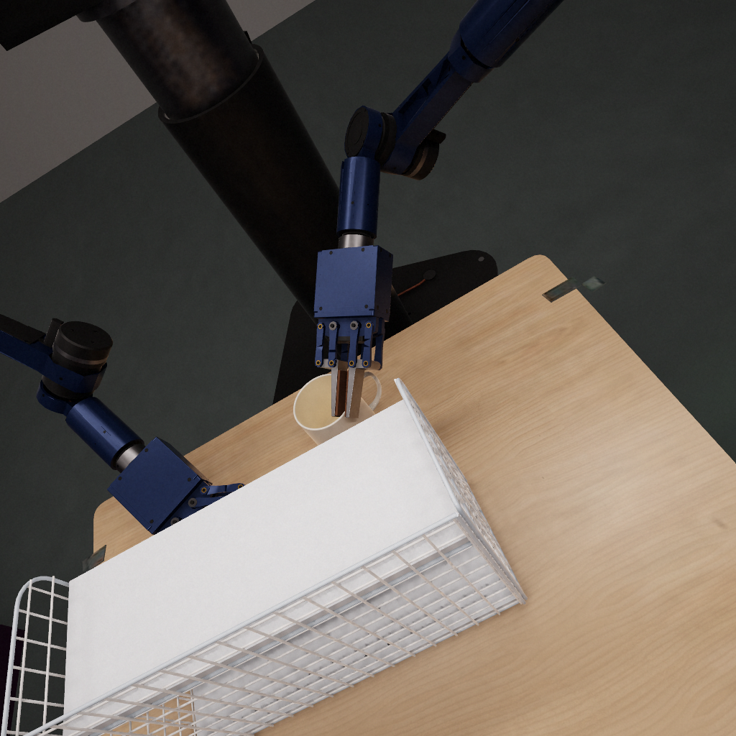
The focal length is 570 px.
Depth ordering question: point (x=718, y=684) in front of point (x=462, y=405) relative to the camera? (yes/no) Yes
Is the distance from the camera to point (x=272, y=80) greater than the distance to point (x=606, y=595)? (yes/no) Yes
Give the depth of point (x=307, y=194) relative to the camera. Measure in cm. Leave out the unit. 80.7
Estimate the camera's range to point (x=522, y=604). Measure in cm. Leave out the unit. 58.6
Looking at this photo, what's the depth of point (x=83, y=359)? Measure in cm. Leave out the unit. 69.2
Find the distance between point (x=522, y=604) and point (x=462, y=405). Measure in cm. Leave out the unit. 25.4
